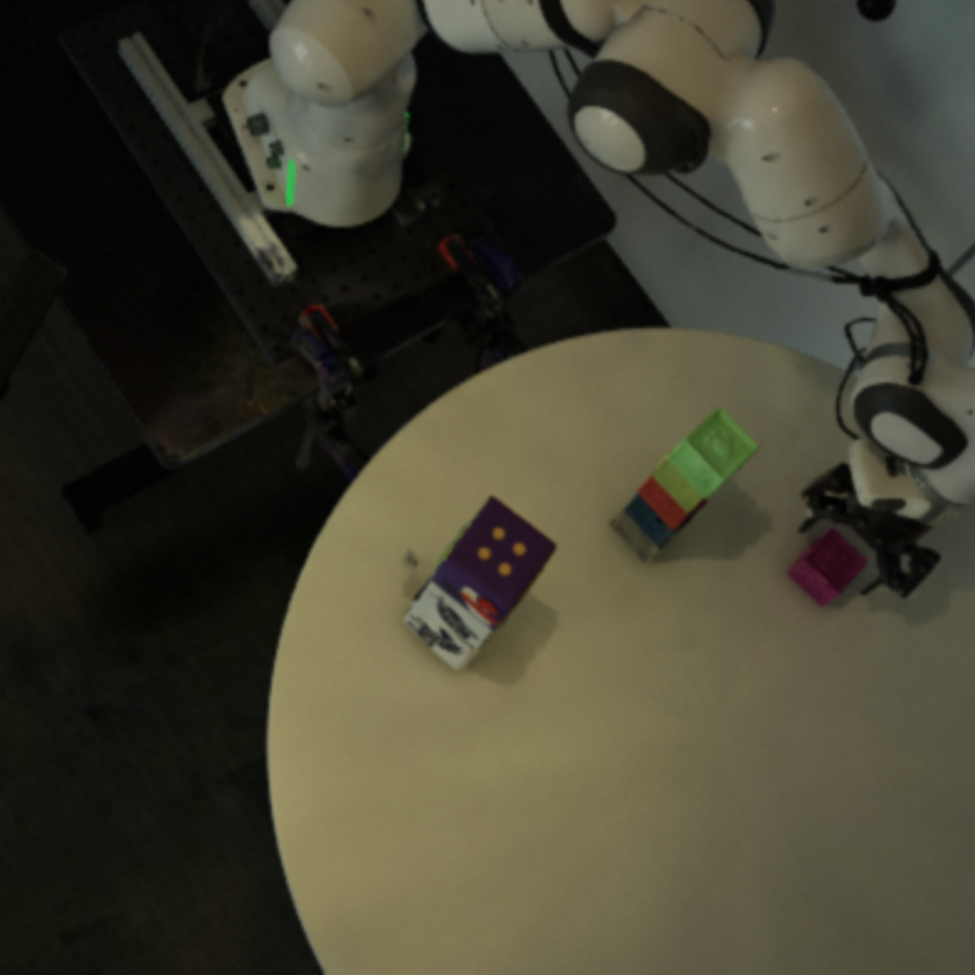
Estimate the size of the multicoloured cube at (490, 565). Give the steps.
Physical size ~ 10.0 cm
Edges: (459, 604), (526, 521)
Size in pixels = sqrt((526 - 459)**2 + (604 - 521)**2) = 107 px
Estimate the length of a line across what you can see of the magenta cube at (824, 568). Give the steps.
Physical size ~ 7.3 cm
Edges: (804, 589), (851, 543)
Size in pixels = sqrt((851 - 804)**2 + (589 - 543)**2) = 66 px
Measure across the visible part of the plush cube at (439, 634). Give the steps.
Physical size ~ 8.3 cm
Edges: (411, 604), (467, 663)
Size in pixels = sqrt((467 - 411)**2 + (663 - 604)**2) = 81 px
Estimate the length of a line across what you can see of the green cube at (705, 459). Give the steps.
Physical size ~ 7.5 cm
Edges: (686, 479), (740, 425)
Size in pixels = sqrt((740 - 686)**2 + (479 - 425)**2) = 76 px
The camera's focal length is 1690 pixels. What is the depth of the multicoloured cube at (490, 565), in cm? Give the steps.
Distance = focal length * physical size / size in pixels = 1690 * 10.0 / 107 = 157.9 cm
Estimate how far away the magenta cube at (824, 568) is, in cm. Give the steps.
Distance = focal length * physical size / size in pixels = 1690 * 7.3 / 66 = 186.9 cm
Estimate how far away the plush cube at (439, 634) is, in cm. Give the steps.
Distance = focal length * physical size / size in pixels = 1690 * 8.3 / 81 = 173.2 cm
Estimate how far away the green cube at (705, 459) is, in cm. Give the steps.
Distance = focal length * physical size / size in pixels = 1690 * 7.5 / 76 = 166.8 cm
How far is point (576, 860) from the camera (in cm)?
166.4
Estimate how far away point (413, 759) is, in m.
1.661
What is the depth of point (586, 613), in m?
1.763
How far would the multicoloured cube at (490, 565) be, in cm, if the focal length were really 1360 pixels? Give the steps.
Distance = focal length * physical size / size in pixels = 1360 * 10.0 / 107 = 127.1 cm
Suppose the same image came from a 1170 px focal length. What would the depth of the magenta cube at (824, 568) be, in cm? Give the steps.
Distance = focal length * physical size / size in pixels = 1170 * 7.3 / 66 = 129.4 cm
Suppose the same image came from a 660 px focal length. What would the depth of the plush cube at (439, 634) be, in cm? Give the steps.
Distance = focal length * physical size / size in pixels = 660 * 8.3 / 81 = 67.6 cm
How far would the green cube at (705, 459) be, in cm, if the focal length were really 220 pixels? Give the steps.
Distance = focal length * physical size / size in pixels = 220 * 7.5 / 76 = 21.7 cm
